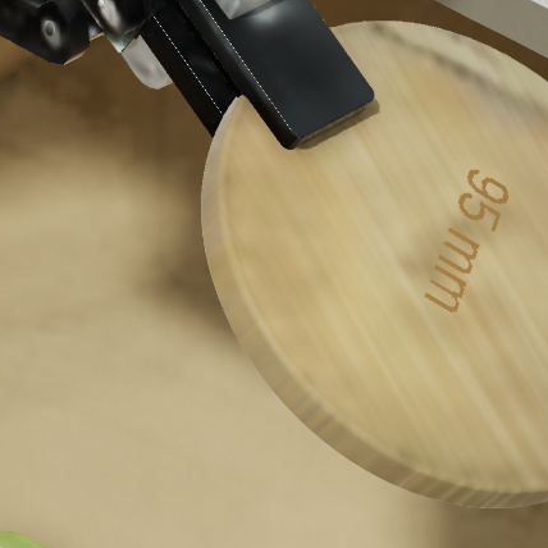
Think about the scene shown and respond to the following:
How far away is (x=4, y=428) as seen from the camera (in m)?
0.74

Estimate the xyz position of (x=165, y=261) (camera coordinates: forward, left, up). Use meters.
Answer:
(0.785, 0.031, 0.004)

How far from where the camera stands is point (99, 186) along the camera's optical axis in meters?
0.81

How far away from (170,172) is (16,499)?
140 millimetres

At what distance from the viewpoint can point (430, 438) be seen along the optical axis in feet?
1.54

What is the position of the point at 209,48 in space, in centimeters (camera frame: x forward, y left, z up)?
(48.8, 1.2, 4.1)

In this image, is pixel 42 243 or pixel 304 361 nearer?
pixel 304 361

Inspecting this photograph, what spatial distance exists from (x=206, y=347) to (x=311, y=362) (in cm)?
29.4

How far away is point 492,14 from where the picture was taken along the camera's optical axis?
0.64 m

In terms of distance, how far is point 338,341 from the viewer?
18.48 inches

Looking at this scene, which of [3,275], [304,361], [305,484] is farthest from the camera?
[3,275]

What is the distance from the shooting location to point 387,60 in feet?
1.66

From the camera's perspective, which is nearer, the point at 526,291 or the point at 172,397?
the point at 526,291

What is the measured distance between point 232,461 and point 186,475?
1.3 centimetres

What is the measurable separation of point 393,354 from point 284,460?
0.25 metres

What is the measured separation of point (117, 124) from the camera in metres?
0.83

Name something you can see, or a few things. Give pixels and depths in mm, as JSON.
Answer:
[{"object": "wooden coaster", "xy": [476, 355], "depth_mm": 482}]

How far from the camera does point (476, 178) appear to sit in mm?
502
